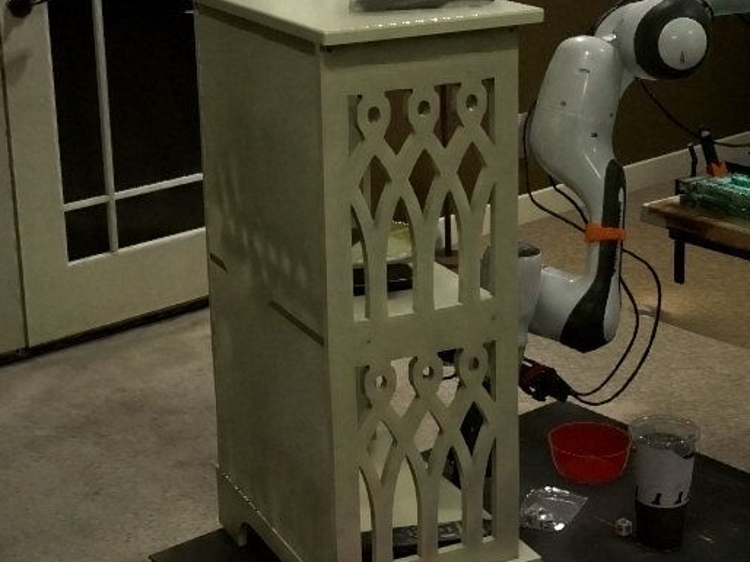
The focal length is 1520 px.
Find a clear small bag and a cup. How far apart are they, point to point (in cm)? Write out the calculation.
Clear small bag: at (552, 508), depth ≈ 205.8 cm
Cup: at (660, 524), depth ≈ 196.9 cm
Difference across the image ≈ 12.4 cm
Depth difference = 205.8 − 196.9 = 8.9 cm
Straight-line distance = √(difference across the image² + depth difference²) = √(12.4² + 8.9²) = 15.3 cm
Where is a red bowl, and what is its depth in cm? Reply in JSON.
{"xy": [578, 459], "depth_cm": 214.8}
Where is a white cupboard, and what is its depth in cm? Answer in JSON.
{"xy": [282, 342], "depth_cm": 177.2}
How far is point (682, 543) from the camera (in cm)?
199.6
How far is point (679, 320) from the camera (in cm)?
391.0
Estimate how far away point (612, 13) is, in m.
2.147
